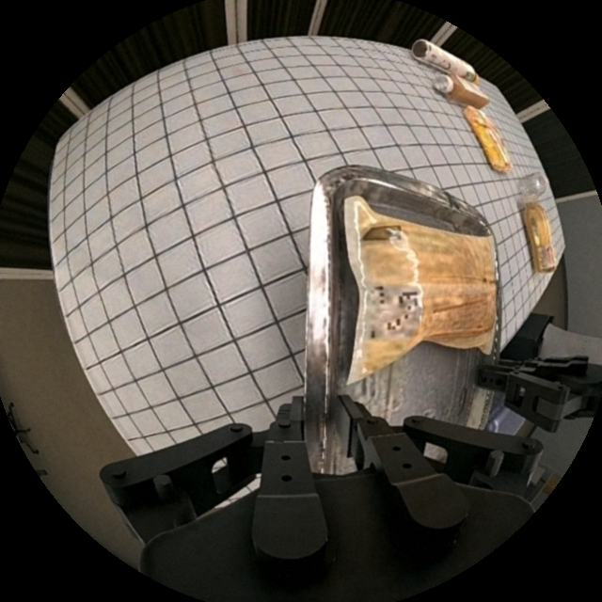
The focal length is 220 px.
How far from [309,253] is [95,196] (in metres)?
0.299

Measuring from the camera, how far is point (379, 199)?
0.131 metres

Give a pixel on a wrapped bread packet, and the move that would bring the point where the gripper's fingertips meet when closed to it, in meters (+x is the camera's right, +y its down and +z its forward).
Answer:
[449,277], offset (0.075, -0.079, -0.006)

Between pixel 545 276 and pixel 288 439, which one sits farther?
pixel 545 276

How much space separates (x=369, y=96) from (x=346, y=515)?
411mm

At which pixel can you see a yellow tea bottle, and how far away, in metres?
(533, 220), 0.249 metres

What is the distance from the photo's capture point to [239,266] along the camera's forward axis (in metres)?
0.207

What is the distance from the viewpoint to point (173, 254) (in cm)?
19.5

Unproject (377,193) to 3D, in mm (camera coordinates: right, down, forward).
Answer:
(51, -72, 126)

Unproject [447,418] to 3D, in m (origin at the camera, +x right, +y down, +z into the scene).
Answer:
(0.129, 0.103, 0.142)

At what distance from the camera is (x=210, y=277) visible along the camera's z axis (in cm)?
20.3

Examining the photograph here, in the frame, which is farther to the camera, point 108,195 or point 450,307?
point 108,195

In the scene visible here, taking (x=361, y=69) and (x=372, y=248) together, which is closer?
(x=372, y=248)

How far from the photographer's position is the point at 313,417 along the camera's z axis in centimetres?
10.8

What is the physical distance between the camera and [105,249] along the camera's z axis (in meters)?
0.178

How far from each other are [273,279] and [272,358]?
0.265 feet

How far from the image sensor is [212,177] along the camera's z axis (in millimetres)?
194

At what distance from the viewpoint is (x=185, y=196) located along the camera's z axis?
0.628 ft

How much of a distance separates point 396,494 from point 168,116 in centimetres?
37.3
